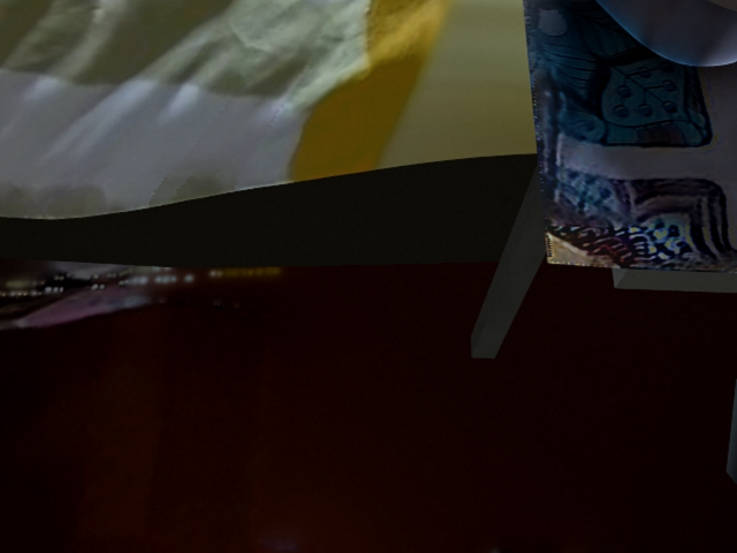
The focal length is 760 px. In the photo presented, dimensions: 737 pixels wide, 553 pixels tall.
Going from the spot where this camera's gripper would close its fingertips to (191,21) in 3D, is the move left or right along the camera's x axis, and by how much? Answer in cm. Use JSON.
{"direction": "left", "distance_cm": 13.0}

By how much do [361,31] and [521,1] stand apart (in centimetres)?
12.1

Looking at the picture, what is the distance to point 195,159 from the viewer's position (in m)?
0.67

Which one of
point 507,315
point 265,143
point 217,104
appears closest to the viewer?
point 217,104

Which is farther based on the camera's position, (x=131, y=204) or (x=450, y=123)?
(x=131, y=204)

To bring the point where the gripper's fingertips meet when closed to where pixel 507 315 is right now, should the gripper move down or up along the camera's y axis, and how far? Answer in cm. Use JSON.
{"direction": "down", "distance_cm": 3.6}

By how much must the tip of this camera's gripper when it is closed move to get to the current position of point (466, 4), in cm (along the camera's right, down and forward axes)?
(7.6, -21.1, 48.9)

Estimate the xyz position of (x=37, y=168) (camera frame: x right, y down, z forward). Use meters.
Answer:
(-0.286, -0.093, 0.657)

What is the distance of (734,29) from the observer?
273 millimetres

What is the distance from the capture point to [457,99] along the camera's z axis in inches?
24.59

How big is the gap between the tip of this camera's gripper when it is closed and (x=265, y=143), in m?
0.60

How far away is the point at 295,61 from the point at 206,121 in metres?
0.10

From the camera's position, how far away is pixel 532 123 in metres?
0.66

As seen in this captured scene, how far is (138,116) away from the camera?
0.62m

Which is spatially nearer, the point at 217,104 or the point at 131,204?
the point at 217,104

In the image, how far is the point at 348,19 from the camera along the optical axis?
0.57m

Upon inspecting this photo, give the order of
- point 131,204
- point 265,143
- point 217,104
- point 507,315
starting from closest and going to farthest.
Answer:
point 217,104
point 265,143
point 131,204
point 507,315

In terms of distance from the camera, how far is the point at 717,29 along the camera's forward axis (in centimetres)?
27.6

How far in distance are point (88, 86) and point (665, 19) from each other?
0.45m

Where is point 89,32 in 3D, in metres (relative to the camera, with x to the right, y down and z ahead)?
(-0.212, -0.185, 0.578)

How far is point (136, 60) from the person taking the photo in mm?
582

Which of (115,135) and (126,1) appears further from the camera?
(115,135)

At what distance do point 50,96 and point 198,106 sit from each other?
0.11 metres

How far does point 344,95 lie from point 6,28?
0.860 feet

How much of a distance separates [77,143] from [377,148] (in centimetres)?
25.3

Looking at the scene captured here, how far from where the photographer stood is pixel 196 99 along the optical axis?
1.993 feet

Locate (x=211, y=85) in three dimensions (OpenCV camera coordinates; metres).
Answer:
(-0.124, -0.150, 0.597)
